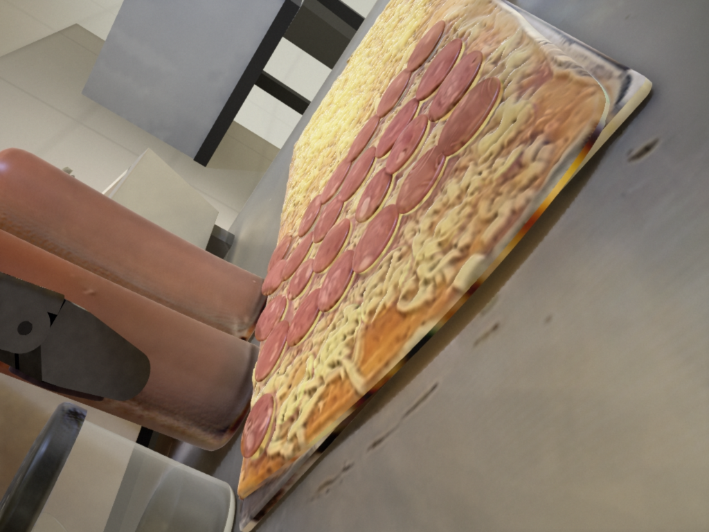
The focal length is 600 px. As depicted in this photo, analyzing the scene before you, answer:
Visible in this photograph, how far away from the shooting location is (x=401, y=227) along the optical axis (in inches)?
10.41

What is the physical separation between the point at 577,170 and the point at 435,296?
0.06 m

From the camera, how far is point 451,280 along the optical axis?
8.14 inches

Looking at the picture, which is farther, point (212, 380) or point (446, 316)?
point (212, 380)

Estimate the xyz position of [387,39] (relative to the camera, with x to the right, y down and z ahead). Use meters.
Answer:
(0.027, -0.189, 0.504)

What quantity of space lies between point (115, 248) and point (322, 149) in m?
0.19

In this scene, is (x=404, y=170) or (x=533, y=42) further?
(x=404, y=170)

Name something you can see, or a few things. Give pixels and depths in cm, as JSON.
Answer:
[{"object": "ham slice", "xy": [261, 408], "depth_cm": 29.6}]

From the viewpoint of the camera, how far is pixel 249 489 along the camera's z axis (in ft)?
0.93

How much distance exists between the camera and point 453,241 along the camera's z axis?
0.21 metres

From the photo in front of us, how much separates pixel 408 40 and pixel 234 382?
26.8 centimetres

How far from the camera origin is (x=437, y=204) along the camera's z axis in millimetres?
241

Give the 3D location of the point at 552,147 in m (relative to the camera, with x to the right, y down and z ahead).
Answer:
(0.063, -0.037, 0.191)

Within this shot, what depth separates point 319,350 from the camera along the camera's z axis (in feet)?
0.92

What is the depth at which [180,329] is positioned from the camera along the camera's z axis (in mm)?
364

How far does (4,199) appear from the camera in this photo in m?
0.40

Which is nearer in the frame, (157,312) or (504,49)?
(504,49)

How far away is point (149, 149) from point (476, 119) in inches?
24.76
